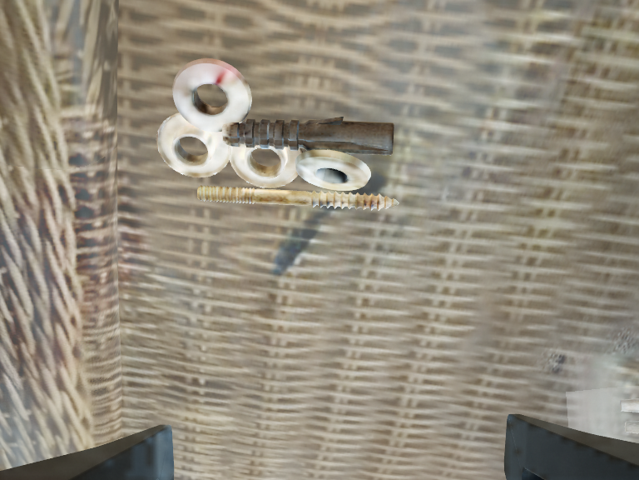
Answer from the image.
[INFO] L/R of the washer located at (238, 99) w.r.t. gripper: left
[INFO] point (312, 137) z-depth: 9.1 inches
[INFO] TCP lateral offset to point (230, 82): left 1.2 inches
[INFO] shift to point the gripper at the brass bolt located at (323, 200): left 0.1 inches / up 1.5 inches
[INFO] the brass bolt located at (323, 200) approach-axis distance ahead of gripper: 3.5 inches
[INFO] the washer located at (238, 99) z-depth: 9.1 inches
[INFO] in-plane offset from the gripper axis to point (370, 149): right 0.4 inches / up 2.3 inches
